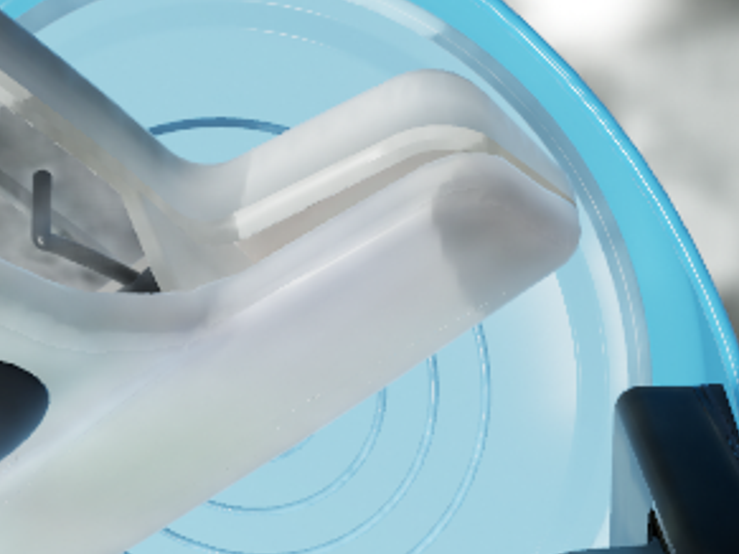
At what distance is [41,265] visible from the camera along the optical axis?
17.9 centimetres

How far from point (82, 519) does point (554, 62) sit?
76 mm

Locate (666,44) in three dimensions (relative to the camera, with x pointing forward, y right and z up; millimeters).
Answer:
(227, 35, 27)

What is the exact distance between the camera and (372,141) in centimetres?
16.9

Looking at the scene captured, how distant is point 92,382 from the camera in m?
0.156

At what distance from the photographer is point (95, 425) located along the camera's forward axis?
173mm

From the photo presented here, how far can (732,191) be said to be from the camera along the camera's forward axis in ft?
0.754

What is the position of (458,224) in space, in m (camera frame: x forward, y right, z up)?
(0.166, 0.008, 0.005)

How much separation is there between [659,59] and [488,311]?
0.195 feet

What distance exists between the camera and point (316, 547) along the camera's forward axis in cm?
20.5

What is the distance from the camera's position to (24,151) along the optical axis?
0.170m

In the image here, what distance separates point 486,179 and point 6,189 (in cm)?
4.3

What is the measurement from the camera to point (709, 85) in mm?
227

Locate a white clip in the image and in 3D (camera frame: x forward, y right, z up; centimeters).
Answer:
(196, 321), at (16.5, -1.5, -0.4)
